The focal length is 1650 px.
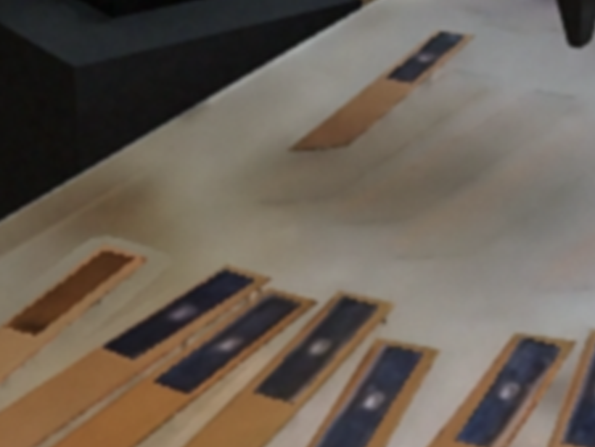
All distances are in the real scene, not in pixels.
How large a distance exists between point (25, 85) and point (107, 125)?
4.3cm

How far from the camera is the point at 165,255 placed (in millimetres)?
484

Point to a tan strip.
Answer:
(368, 115)

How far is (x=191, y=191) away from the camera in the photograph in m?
0.523

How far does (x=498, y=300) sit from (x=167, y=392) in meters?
0.104

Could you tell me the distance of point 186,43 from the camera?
65.1cm

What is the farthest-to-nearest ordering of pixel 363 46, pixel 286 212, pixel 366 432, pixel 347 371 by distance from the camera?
pixel 363 46, pixel 286 212, pixel 347 371, pixel 366 432

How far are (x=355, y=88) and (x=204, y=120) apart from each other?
62mm

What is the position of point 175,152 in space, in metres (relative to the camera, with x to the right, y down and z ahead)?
(-0.041, -0.024, 0.550)

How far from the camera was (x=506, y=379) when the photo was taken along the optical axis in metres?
0.423

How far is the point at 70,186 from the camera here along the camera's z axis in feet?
1.721

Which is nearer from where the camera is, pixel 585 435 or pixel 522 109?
pixel 585 435

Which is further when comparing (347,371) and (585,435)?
(347,371)

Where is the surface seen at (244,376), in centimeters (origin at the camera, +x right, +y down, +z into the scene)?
(-1.4, 3.9, 42.5)

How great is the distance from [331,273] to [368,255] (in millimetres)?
16

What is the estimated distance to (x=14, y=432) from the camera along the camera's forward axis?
0.397 metres

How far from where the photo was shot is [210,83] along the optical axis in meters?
0.666

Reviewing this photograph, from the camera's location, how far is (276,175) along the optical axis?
1.755 feet
